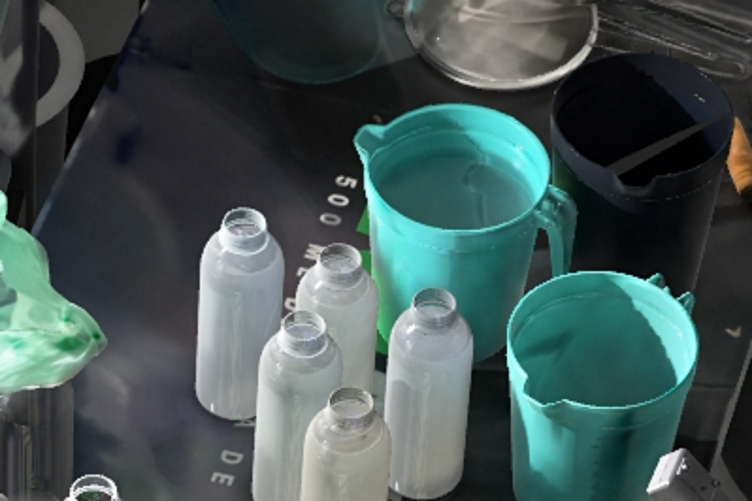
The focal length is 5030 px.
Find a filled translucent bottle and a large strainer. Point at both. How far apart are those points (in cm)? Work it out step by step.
Filled translucent bottle: pixel (413, 400), depth: about 404.5 cm
Large strainer: pixel (460, 12), depth: about 449.9 cm
Gap in the image plane: about 31.7 cm
Depth gap = 449.9 - 404.5 = 45.4 cm
Straight-line distance = sqrt(gap in the image plane^2 + depth gap^2) = sqrt(31.7^2 + 45.4^2) = 55.4 cm
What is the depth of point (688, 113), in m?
4.290
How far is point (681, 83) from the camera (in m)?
4.279
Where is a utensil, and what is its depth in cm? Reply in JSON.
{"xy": [745, 181], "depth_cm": 441.1}
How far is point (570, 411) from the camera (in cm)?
398.7
